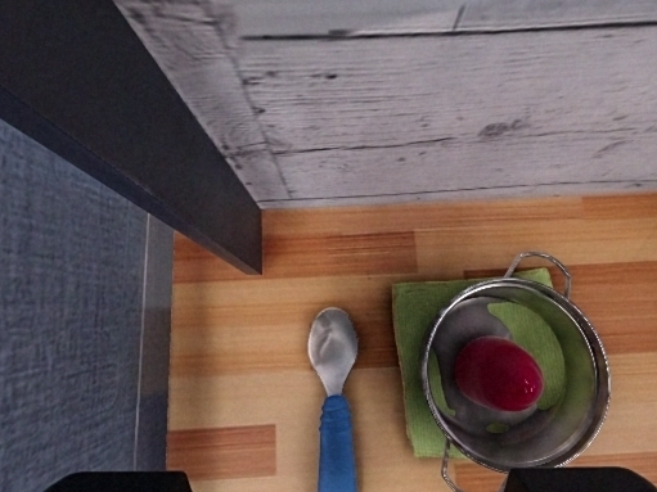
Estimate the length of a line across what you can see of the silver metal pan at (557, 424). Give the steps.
Real span ≈ 9.9 cm
Edges: (433, 418), (596, 330)
Apparent span = sqrt((596 - 433)^2 + (418 - 330)^2) = 185 px
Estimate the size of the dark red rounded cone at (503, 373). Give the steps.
Real span ≈ 4.6 cm
Edges: (454, 373), (542, 373)
Apparent span = 542 - 454 = 88 px
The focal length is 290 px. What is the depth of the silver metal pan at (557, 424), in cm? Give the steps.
Depth = focal length * real span / apparent span = 290 * 9.9 / 185 = 15.5 cm
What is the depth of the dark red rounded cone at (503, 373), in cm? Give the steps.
Depth = focal length * real span / apparent span = 290 * 4.6 / 88 = 15.2 cm
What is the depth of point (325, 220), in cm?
20.3
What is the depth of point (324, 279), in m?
0.197
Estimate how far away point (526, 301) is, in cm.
17.9
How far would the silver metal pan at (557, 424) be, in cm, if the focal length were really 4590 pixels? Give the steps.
Depth = focal length * real span / apparent span = 4590 * 9.9 / 185 = 245.6 cm
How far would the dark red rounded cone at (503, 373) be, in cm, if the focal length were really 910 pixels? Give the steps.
Depth = focal length * real span / apparent span = 910 * 4.6 / 88 = 47.6 cm
